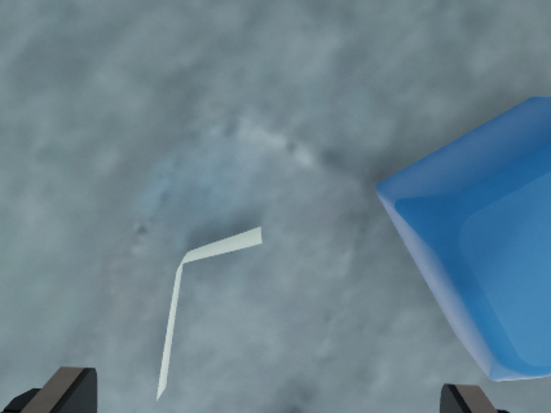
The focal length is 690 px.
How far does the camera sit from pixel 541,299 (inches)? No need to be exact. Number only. 7
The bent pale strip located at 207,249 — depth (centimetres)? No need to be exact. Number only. 23
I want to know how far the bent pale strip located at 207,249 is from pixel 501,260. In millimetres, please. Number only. 96
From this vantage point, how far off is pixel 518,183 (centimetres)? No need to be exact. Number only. 17
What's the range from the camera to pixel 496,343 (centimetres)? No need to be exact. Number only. 18
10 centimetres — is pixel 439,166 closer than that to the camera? No.
